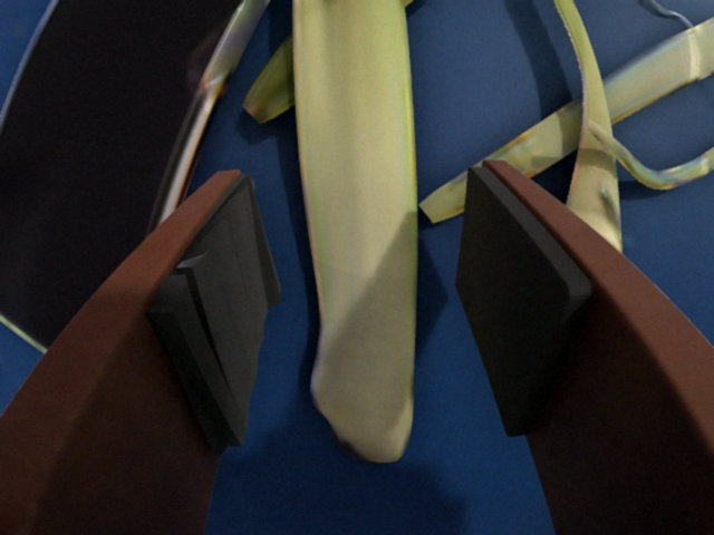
[INFO] depth reading for the spot at pixel (37,78): 0.069 m
[INFO] depth reading for the spot at pixel (404,40): 0.067 m
[INFO] depth reading for the spot at pixel (13,184): 0.072 m
[INFO] depth reading for the spot at pixel (393,351): 0.078 m
[INFO] depth reading for the spot at pixel (469,282): 0.063 m
[INFO] depth reading for the spot at pixel (314,97): 0.069 m
